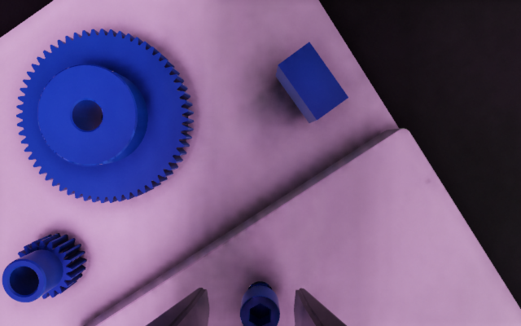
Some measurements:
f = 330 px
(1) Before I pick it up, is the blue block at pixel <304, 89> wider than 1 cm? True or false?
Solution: True.
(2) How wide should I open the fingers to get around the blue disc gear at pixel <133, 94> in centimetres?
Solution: 6.1 cm.
